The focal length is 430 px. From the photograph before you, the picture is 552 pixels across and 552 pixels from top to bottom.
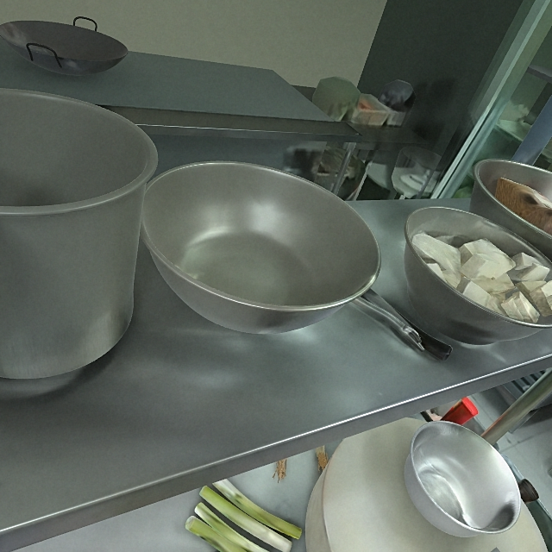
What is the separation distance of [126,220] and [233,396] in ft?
0.49

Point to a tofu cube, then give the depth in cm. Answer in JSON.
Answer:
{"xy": [483, 266], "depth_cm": 42.4}

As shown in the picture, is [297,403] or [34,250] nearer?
[34,250]

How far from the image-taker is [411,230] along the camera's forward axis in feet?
1.49

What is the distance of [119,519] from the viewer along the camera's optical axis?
25.86 inches

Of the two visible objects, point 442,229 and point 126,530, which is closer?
point 442,229

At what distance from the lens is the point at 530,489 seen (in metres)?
0.75

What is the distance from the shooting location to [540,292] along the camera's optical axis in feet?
1.32

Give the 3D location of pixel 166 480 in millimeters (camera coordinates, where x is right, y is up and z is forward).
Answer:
(-68, -126, 266)

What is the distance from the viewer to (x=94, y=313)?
0.916 ft

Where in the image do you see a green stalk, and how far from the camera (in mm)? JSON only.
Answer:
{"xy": [210, 536], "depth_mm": 651}

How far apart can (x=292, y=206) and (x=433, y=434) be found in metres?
0.49

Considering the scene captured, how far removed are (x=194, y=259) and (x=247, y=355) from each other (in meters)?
0.12

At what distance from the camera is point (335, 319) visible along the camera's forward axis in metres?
0.41

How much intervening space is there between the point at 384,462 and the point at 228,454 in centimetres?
52.0

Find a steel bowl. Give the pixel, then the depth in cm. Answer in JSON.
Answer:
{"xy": [220, 258], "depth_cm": 44.0}

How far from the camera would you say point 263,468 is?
2.535ft

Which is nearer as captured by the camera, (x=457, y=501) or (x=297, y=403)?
(x=297, y=403)

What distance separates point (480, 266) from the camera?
42.3 centimetres

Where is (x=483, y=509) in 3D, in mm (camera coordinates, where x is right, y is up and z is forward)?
(330, -371, 685)
